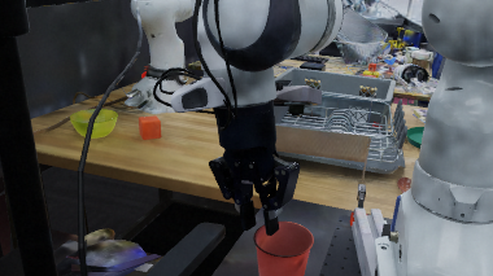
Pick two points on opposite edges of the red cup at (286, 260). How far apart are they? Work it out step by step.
Physical span ≈ 6.7 cm
Opposite edges: (258, 264), (308, 257)
Apparent span = √((308 - 258)² + (264 - 257)²) = 50 px
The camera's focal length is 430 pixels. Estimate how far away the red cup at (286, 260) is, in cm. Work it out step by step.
Depth = focal length · physical span / apparent span = 430 · 6.7 / 50 = 57.6 cm
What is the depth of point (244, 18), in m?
0.37
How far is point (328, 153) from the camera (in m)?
1.02
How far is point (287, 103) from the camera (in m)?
0.59
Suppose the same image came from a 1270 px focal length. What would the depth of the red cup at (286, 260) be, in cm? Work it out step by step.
Depth = focal length · physical span / apparent span = 1270 · 6.7 / 50 = 170.2 cm
